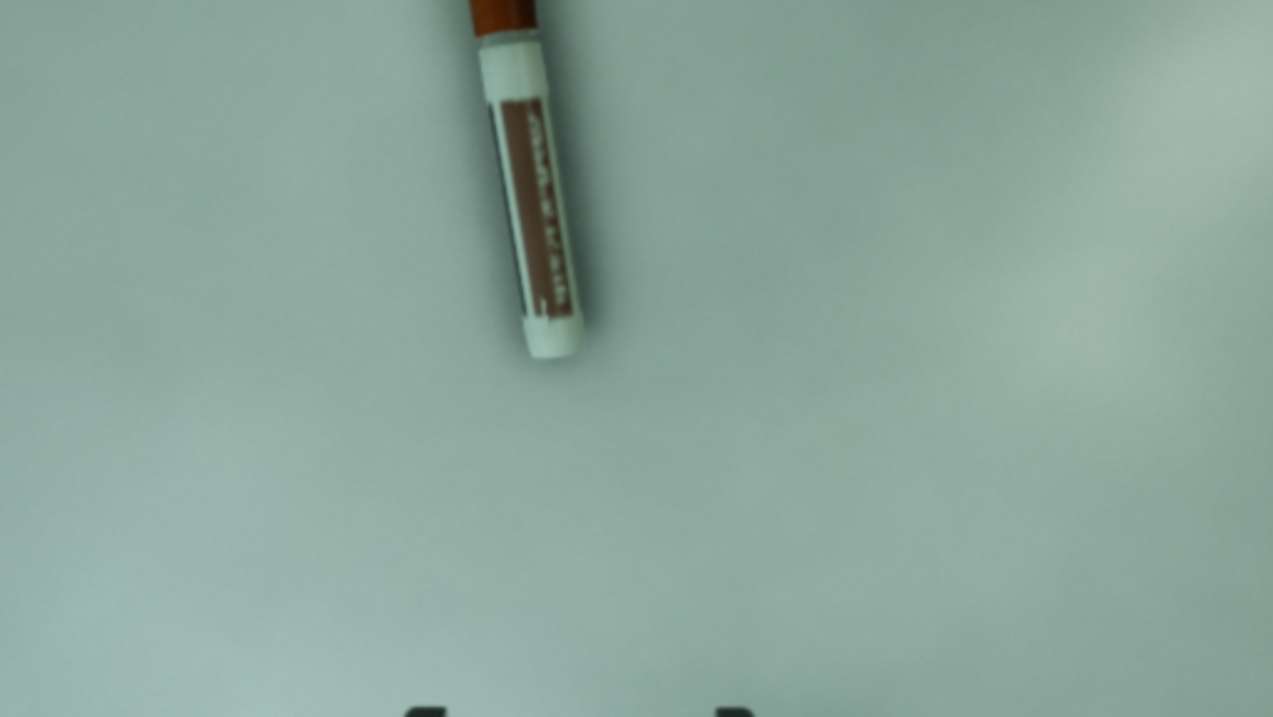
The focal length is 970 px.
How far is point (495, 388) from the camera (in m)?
0.31
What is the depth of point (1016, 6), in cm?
27.5
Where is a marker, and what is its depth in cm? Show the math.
Location: (512, 80)
Endpoints: (506, 32), (560, 356)
Size in pixels = √((560 − 506)² + (356 − 32)²) = 328 px
Real size ≈ 9.1 cm
Depth = focal length × real size / size in pixels = 970 × 9.1 / 328 = 26.9 cm
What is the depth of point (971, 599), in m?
0.33
